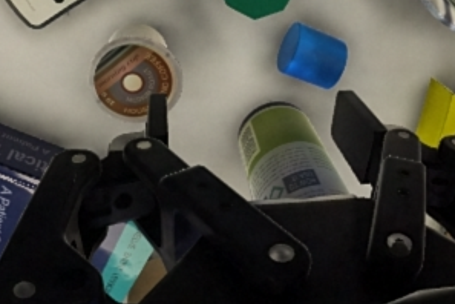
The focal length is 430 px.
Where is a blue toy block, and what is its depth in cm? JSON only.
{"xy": [327, 51], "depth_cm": 23.2}
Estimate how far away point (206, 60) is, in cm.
26.2
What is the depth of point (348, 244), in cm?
8.6
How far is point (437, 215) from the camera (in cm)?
12.2
